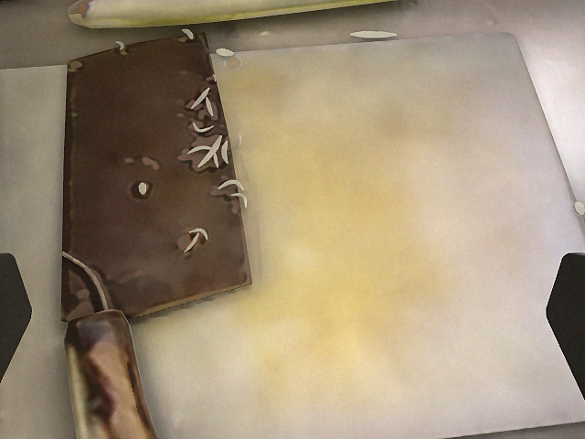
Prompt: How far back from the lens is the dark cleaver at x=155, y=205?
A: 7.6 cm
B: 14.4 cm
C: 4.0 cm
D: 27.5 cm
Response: D

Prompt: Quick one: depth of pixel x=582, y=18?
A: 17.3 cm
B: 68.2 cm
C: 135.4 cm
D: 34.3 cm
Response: D

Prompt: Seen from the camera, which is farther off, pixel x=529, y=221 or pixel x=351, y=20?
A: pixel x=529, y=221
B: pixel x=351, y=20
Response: B

